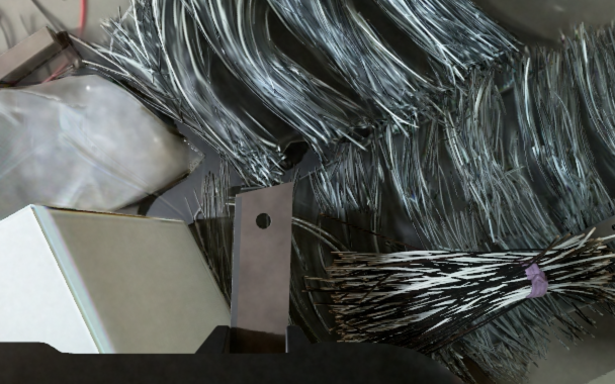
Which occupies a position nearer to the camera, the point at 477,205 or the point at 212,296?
the point at 212,296

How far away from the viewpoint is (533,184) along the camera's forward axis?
1.368 ft

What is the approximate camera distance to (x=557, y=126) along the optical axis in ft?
1.35

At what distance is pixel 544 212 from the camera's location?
41.1cm

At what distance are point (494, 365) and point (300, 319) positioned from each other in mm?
174

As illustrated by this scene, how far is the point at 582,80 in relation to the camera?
1.390 ft

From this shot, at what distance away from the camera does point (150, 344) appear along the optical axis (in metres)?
0.22

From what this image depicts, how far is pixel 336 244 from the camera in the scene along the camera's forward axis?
0.42 metres

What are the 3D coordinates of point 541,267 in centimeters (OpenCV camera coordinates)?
(18.6, 6.0, 36.8)

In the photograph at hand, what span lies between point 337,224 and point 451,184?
11.1 cm

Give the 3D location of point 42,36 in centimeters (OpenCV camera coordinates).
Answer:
(-26.7, -15.6, 43.4)

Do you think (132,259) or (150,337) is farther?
(132,259)

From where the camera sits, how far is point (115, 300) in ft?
0.69

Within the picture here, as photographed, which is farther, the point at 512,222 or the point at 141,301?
the point at 512,222

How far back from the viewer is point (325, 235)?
417 millimetres

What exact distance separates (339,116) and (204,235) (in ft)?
0.55

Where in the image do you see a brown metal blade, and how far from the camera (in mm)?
(252, 267), 138 mm

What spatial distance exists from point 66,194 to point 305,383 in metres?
0.40
